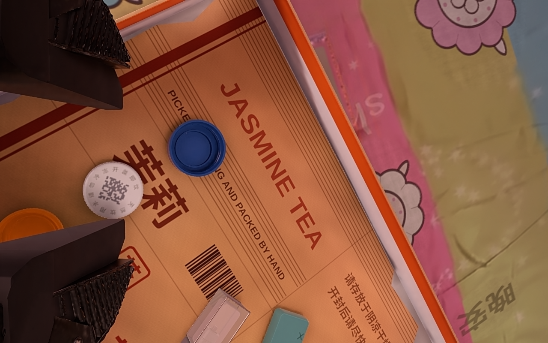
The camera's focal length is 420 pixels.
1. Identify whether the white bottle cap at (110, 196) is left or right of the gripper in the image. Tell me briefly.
It's left for the white bottle cap at (110, 196).
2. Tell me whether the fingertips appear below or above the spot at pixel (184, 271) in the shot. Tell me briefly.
In the shot, the fingertips are above the spot at pixel (184, 271).
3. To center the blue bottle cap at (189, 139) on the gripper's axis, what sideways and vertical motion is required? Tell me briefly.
Move 1.6 cm right and 1.4 cm up.
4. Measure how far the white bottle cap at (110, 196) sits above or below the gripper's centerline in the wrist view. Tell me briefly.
Estimate: 1.7 cm down.
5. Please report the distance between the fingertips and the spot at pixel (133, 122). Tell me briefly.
Something like 4.8 cm.
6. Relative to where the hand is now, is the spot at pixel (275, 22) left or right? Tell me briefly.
Right for the spot at pixel (275, 22).
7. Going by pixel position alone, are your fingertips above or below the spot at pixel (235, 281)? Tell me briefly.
In the shot, the fingertips are above the spot at pixel (235, 281).
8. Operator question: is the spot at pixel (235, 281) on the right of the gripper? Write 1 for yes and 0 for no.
1
